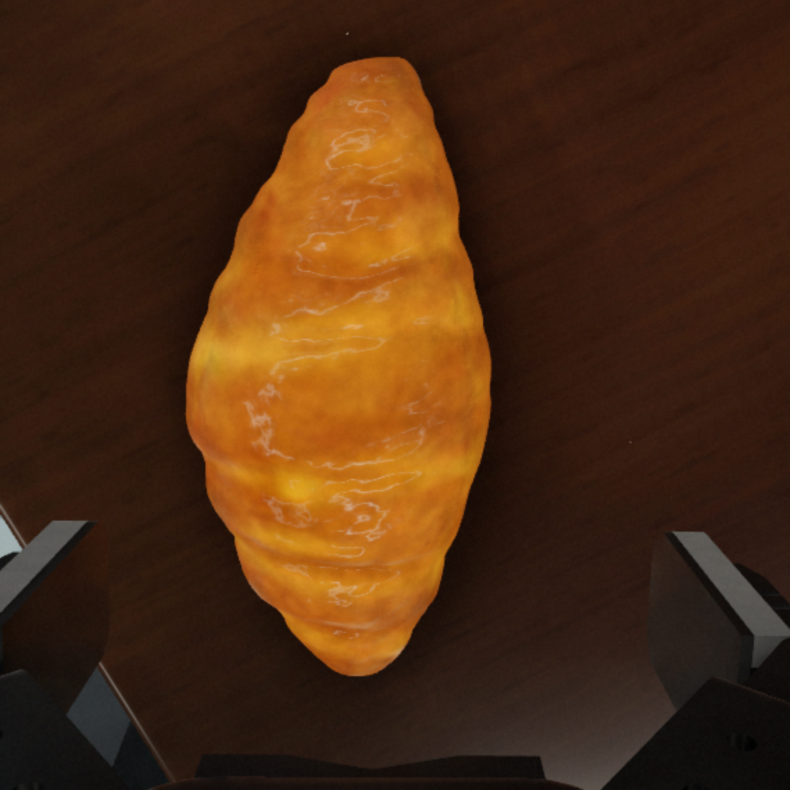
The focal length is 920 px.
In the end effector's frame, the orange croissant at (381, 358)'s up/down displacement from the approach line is 26 mm up.
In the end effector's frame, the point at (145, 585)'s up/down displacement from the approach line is 42 mm down.
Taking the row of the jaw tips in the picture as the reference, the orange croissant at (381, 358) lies above it.
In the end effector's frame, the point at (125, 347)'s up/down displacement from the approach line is 22 mm up.
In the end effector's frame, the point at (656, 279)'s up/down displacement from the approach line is 38 mm up.
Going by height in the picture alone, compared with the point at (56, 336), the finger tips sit lower.
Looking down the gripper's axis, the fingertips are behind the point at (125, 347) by 89 mm.
